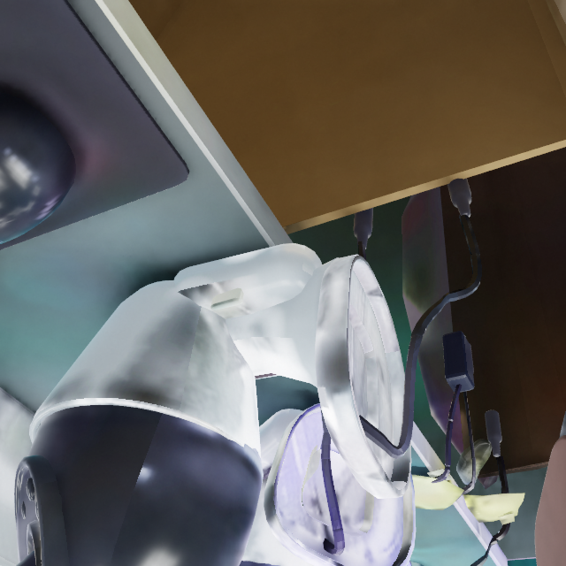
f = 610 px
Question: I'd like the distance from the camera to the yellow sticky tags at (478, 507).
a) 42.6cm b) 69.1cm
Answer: a

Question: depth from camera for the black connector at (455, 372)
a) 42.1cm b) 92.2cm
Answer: a

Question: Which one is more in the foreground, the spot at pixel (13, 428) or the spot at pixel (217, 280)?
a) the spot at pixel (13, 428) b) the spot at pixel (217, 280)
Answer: b

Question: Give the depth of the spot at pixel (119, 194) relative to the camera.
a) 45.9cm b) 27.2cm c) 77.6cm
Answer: b

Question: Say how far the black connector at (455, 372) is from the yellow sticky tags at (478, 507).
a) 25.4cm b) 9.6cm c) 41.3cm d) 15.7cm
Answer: b

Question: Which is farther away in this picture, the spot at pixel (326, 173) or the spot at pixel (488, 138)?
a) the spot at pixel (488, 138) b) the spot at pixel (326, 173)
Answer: b

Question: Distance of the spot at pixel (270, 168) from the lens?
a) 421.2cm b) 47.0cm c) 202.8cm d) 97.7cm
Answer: b

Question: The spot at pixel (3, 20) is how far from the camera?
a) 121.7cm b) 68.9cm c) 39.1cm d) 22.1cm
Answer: d

